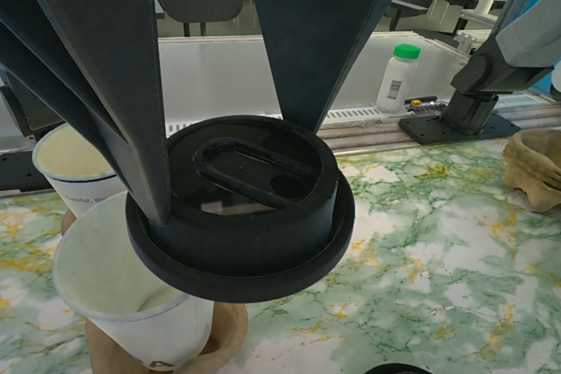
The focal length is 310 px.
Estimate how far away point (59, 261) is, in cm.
15.9
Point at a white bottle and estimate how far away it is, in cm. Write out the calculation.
Position in the image: (393, 74)
Edge pixels: (387, 110), (404, 58)
Size in pixels = sqrt((404 - 387)**2 + (110 - 58)**2) = 55 px
Physical size ~ 9.2 cm
Distance = focal length * physical size / size in pixels = 310 * 9.2 / 55 = 51.9 cm
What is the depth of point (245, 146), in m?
0.125
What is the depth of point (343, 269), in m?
0.314
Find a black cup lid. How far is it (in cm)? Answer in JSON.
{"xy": [229, 207], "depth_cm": 10.1}
